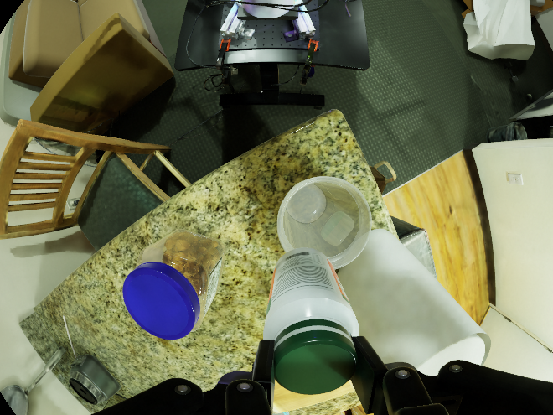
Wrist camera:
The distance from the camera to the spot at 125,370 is 49.6 cm.
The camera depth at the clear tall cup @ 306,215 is 41.7 cm.
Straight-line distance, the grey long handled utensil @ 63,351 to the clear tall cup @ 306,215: 98.7 cm.
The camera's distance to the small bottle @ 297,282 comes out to 12.1 cm.
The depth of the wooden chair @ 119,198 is 74.9 cm.
